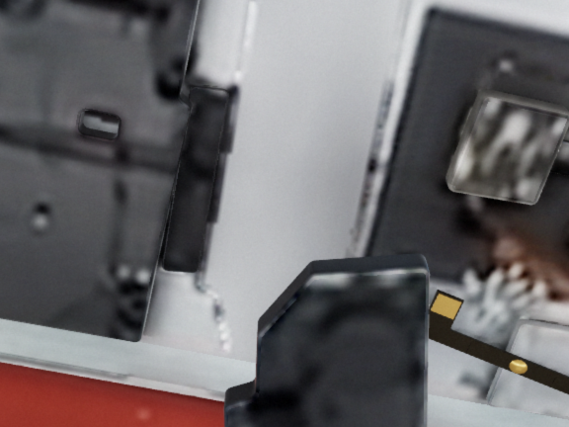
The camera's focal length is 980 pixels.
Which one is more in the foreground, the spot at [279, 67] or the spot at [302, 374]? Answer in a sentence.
That would be the spot at [302, 374].
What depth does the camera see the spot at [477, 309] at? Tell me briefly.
Roughly 13.8 centimeters from the viewpoint.
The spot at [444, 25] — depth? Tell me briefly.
Looks like 12.4 centimeters.
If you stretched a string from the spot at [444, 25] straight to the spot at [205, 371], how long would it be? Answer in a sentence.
That's roughly 5.9 centimeters.
